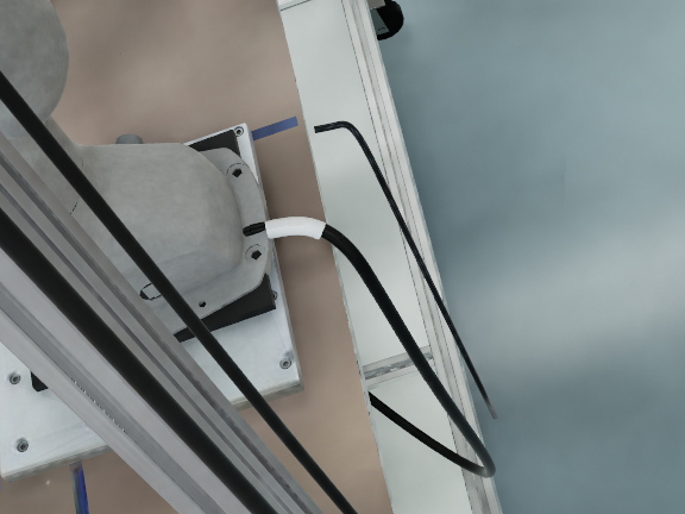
(1) Tell me the distance from the viewpoint to the point at (x=504, y=118).
Solution: About 2.44 m
(2) Depth of the point at (x=673, y=340) from the viewer?
Solution: About 2.22 m
(3) the depth at the point at (x=456, y=23)?
Solution: About 2.54 m
